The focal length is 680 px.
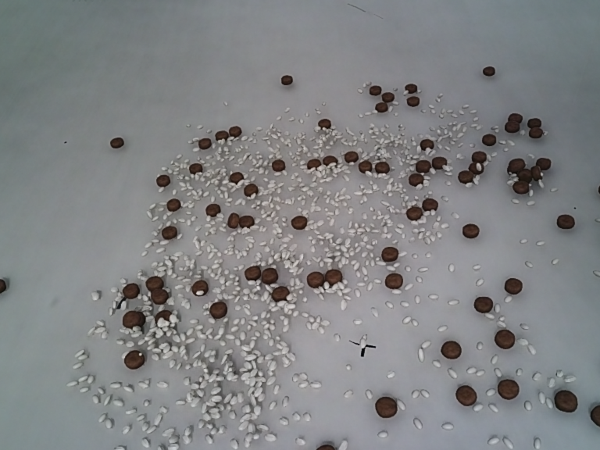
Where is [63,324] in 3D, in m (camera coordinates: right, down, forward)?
(-0.100, 0.042, 0.290)

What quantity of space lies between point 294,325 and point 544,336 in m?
0.10

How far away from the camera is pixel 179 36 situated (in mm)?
508

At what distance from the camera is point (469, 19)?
0.47 meters

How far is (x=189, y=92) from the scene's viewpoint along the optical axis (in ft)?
1.43

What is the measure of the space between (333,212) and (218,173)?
7.3 cm

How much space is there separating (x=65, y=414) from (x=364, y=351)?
11.4cm

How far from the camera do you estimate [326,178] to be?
1.124 ft

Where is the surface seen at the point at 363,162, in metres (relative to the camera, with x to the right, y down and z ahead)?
(0.033, -0.032, 0.346)

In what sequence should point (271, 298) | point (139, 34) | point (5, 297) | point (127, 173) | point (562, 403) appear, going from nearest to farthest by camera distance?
1. point (562, 403)
2. point (271, 298)
3. point (5, 297)
4. point (127, 173)
5. point (139, 34)

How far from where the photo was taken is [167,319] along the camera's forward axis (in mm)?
278

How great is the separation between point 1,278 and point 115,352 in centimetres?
8.3

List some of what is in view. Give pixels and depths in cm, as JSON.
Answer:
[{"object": "rice grain", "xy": [156, 272], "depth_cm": 30.4}]

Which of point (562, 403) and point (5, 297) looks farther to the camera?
point (5, 297)

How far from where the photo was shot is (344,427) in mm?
233

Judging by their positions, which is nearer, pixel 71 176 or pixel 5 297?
pixel 5 297

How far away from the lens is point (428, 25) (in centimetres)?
46.9

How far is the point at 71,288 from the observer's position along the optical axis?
30.7cm
